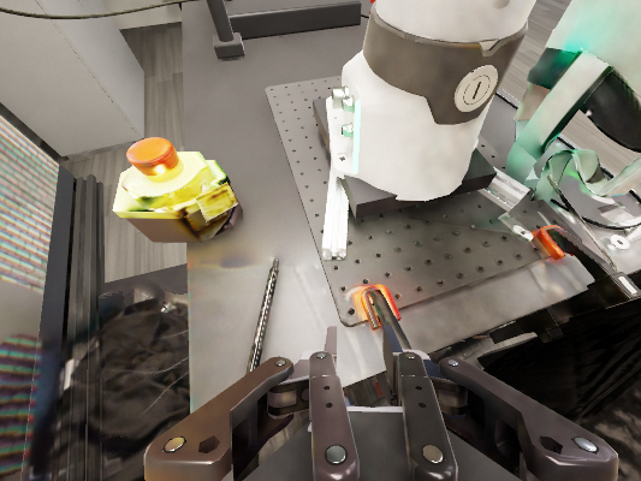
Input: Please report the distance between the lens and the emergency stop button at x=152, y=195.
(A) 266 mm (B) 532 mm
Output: A
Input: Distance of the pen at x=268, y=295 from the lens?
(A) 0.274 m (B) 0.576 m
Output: A
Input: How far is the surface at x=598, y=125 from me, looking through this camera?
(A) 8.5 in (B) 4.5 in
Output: A
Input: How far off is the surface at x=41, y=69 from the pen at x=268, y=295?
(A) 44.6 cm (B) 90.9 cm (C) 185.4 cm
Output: C
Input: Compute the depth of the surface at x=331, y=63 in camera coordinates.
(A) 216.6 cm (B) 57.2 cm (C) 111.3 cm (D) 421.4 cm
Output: B
